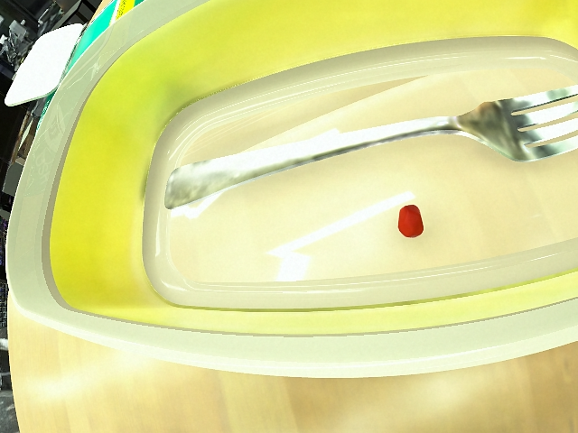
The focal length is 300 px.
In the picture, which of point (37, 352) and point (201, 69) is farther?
point (37, 352)

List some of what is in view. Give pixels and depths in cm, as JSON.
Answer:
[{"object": "steel fork", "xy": [489, 115], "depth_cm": 8.8}]

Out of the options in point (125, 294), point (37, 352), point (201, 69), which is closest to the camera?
point (125, 294)

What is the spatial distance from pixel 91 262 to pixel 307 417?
0.096m

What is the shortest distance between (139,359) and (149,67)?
133 millimetres

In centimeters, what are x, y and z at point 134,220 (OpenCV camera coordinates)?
(-6.9, 0.2, 12.2)

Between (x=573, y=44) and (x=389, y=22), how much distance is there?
0.090 metres

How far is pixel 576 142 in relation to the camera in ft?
0.225

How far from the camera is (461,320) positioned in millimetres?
35

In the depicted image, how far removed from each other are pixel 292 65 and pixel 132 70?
2.80 inches

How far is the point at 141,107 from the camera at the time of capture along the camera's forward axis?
0.123 meters

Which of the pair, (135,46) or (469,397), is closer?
(469,397)

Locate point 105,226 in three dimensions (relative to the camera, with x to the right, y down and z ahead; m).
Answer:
(-0.075, 0.004, 0.107)

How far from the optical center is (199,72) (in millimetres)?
119

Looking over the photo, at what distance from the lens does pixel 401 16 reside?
92 millimetres

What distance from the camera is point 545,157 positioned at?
7.6 cm

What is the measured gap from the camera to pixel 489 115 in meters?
0.088

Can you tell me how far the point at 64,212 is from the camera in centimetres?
9.1
